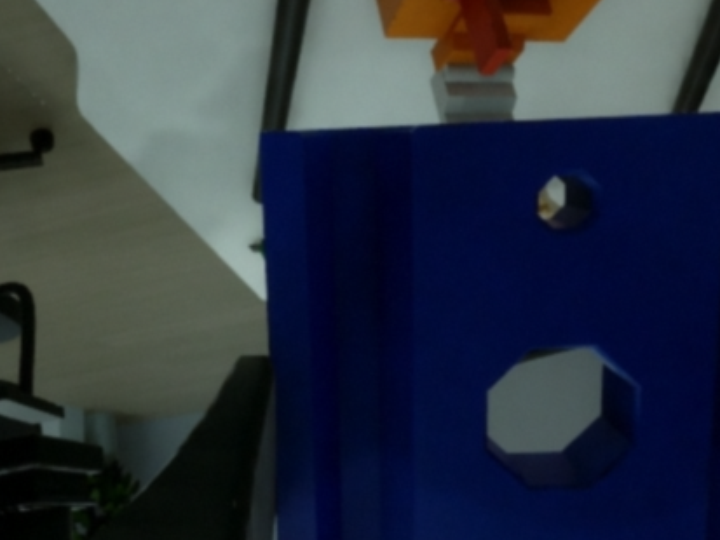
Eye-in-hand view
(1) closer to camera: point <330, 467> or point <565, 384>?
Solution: point <330, 467>
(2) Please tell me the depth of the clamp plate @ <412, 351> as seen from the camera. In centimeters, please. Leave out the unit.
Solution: 10.9
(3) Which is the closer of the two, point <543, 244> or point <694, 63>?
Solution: point <543, 244>
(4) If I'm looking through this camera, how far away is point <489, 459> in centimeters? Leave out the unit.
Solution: 11.3
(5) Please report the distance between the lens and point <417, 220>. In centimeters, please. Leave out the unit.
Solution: 10.4
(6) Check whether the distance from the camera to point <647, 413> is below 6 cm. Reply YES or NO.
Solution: NO
